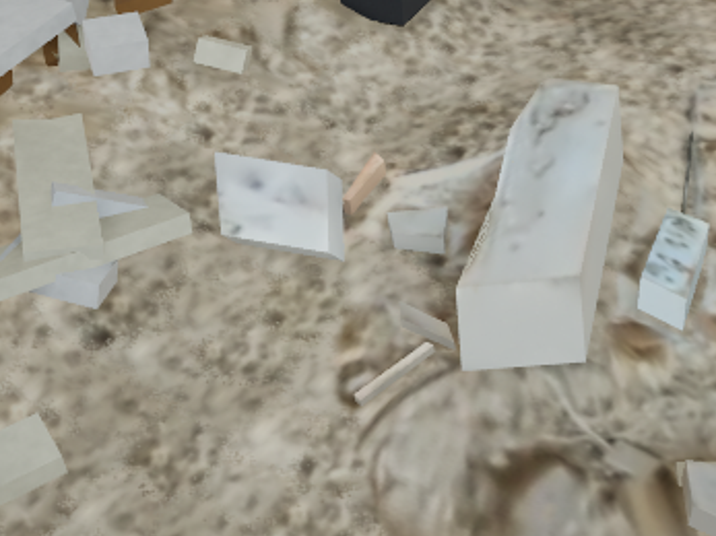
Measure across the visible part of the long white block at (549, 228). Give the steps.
Actual span ≈ 16.1 cm
Opposite edges: (485, 217), (608, 240)
Span in pixels = √((608 - 485)² + (240 - 217)²) = 125 px
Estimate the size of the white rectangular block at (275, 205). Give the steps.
Actual span ≈ 17.1 cm
Opposite edges: (218, 196), (342, 216)
Span in pixels = √((342 - 218)² + (216 - 196)²) = 126 px
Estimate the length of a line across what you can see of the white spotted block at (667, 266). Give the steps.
Actual span ≈ 6.9 cm
Opposite edges: (648, 260), (699, 276)
Span in pixels = √((699 - 648)² + (276 - 260)²) = 53 px
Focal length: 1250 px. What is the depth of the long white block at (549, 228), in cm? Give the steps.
Distance from the camera = focal length · actual span / span in pixels = 1250 · 16.1 / 125 = 161.0 cm
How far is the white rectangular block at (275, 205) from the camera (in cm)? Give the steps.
Distance from the camera = focal length · actual span / span in pixels = 1250 · 17.1 / 126 = 169.6 cm
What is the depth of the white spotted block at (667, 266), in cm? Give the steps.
Distance from the camera = focal length · actual span / span in pixels = 1250 · 6.9 / 53 = 162.7 cm
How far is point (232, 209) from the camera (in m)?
1.705
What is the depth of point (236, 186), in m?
1.728
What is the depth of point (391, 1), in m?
1.972
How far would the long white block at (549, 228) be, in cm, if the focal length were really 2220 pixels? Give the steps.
Distance from the camera = focal length · actual span / span in pixels = 2220 · 16.1 / 125 = 285.9 cm
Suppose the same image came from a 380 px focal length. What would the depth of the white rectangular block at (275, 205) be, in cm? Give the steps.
Distance from the camera = focal length · actual span / span in pixels = 380 · 17.1 / 126 = 51.6 cm
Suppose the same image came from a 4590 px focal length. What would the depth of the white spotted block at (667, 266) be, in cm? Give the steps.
Distance from the camera = focal length · actual span / span in pixels = 4590 · 6.9 / 53 = 597.6 cm
